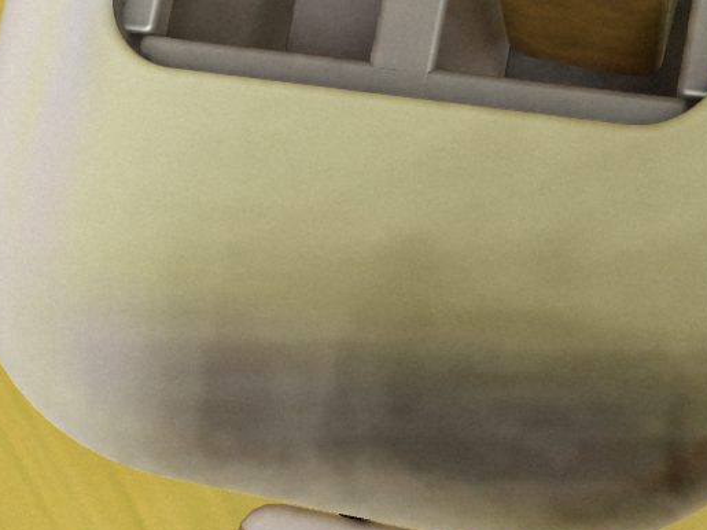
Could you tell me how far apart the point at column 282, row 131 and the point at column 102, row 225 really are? Best guess: 30 millimeters.
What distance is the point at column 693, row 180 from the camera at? I'd estimate 180 millimeters.
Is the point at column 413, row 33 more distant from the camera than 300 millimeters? No.
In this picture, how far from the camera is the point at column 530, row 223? Approximately 184 millimeters.
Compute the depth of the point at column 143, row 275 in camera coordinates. 194 millimeters, roughly.
